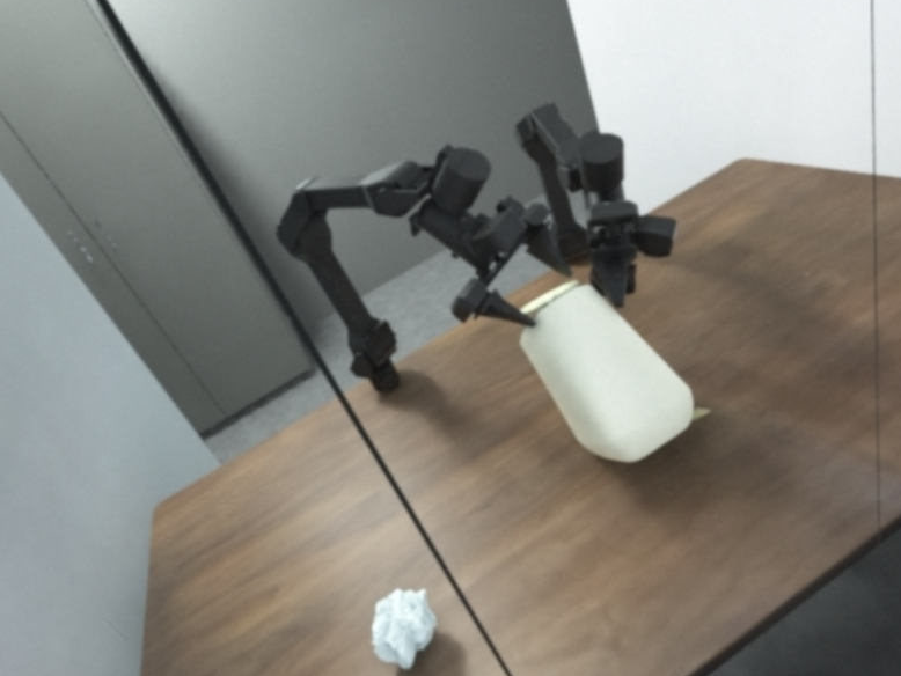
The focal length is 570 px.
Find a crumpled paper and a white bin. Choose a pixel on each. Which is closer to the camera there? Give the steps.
Crumpled paper: at (408, 622), depth ≈ 61.2 cm
White bin: at (599, 394), depth ≈ 68.3 cm
Compare the depths: 61.2 < 68.3
Answer: crumpled paper
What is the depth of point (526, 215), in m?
0.751
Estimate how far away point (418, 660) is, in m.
0.638
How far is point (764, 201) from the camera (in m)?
1.114
